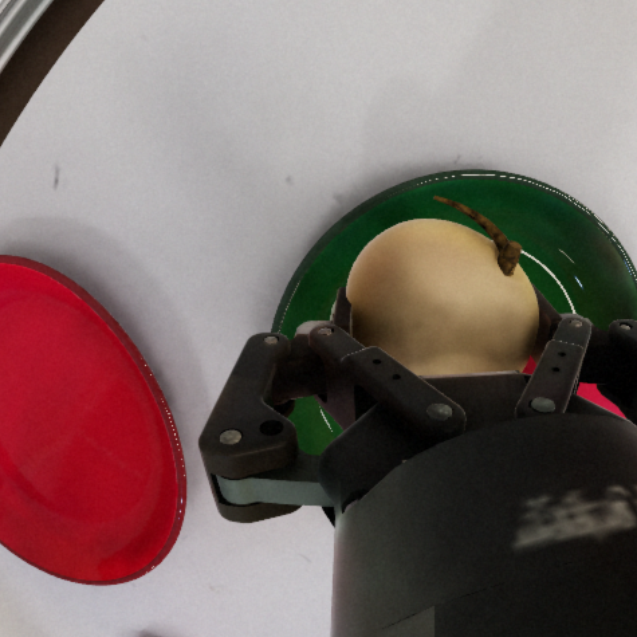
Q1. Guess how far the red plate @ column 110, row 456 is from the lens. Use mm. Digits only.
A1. 311

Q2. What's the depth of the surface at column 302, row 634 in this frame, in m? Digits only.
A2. 0.328

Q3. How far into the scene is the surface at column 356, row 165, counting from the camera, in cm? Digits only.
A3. 26.4

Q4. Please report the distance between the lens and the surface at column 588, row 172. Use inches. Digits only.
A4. 9.8

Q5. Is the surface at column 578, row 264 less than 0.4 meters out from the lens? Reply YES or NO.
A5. YES

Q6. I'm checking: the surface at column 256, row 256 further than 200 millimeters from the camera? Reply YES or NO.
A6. YES

